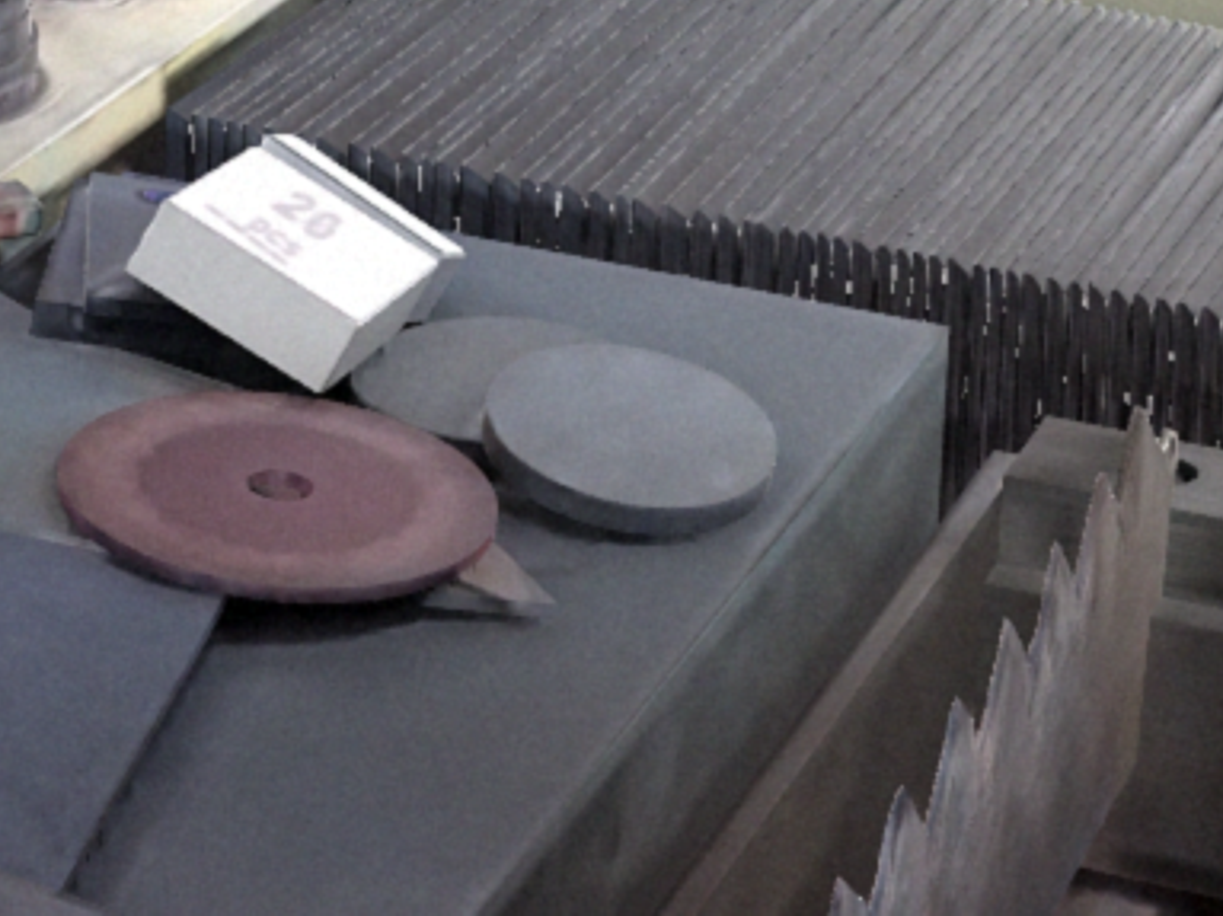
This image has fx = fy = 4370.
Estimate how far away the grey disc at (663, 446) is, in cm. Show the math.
Real size ~ 7.3 cm
Opposite edges: (485, 410), (772, 468)
Size in pixels = sqrt((772 - 485)**2 + (468 - 410)**2) = 293 px
Depth = focal length * real size / size in pixels = 4370 * 7.3 / 293 = 108.9 cm
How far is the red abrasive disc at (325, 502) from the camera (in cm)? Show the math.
Real size ~ 10.6 cm
Opposite edges: (57, 469), (494, 524)
Size in pixels = sqrt((494 - 57)**2 + (524 - 469)**2) = 440 px
Depth = focal length * real size / size in pixels = 4370 * 10.6 / 440 = 105.3 cm
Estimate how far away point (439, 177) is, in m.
1.275
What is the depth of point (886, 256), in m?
1.238
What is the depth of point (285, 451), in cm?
108.1
